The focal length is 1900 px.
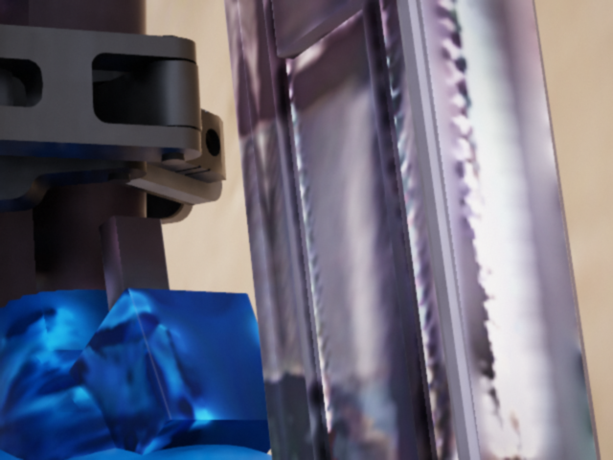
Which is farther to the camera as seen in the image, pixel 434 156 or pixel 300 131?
pixel 300 131

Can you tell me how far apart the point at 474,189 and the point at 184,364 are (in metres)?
0.10

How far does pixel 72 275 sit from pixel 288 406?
10.0cm

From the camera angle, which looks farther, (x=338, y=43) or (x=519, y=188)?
(x=338, y=43)

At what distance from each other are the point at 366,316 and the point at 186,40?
0.339 feet

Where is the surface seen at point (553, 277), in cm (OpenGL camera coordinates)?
(3.9, -0.8, -30.4)

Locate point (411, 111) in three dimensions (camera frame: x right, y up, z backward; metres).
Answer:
(0.017, 0.019, -0.310)

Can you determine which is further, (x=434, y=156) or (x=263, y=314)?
(x=263, y=314)

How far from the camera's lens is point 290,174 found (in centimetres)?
33.9

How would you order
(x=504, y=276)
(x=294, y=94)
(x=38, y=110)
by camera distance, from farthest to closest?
(x=38, y=110), (x=294, y=94), (x=504, y=276)

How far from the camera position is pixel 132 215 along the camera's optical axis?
0.44 metres

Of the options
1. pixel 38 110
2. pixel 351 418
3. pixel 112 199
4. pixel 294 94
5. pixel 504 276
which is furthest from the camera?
pixel 112 199

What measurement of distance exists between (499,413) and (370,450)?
32 millimetres

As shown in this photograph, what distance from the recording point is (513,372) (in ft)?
0.97

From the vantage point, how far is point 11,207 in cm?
41.4

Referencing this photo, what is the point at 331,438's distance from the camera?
1.069 feet

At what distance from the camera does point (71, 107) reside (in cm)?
38.5

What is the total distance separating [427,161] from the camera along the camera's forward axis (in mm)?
299

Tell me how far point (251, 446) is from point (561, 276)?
101 millimetres

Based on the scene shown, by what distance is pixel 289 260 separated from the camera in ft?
1.12

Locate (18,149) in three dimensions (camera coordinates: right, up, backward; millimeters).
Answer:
(-58, 16, -386)

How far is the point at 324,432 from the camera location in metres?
0.33

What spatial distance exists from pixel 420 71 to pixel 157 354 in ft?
0.33
